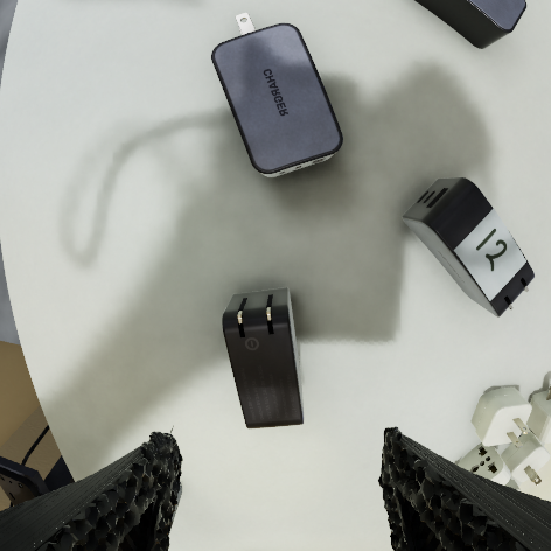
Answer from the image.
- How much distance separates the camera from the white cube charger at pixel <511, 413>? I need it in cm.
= 16.5
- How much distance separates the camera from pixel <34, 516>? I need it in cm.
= 3.3
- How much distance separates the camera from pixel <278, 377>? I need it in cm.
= 14.3
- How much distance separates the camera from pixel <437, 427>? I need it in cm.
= 19.6
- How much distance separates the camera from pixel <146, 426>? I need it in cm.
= 20.5
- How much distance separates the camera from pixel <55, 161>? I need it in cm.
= 16.0
